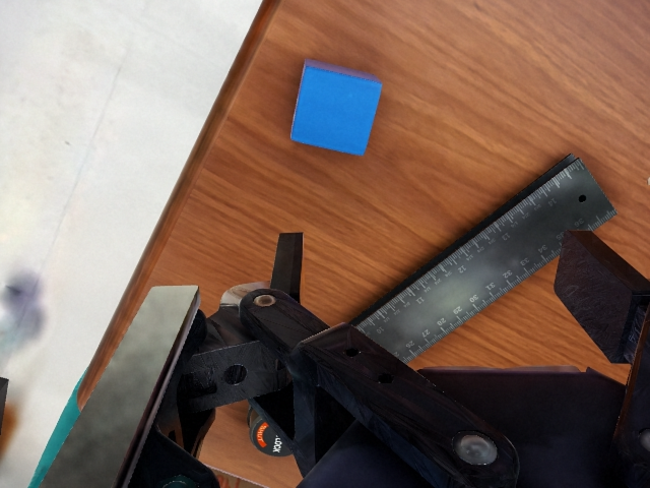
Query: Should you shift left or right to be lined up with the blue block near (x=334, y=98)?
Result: left
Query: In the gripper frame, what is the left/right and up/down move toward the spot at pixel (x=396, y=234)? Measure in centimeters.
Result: right: 0.4 centimeters; down: 3.2 centimeters
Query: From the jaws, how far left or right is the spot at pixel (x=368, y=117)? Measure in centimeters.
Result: left: 1.5 centimeters
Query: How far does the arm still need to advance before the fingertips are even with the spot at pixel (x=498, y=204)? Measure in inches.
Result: roughly 3.3 inches
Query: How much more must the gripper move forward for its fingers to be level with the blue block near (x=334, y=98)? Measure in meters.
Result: roughly 0.051 meters
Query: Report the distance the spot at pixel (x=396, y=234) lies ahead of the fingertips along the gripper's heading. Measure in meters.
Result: roughly 0.081 meters
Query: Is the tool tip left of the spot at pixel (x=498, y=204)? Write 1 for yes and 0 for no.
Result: 1
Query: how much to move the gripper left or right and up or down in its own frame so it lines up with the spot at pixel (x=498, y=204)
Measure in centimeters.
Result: right: 5.2 centimeters; down: 1.8 centimeters
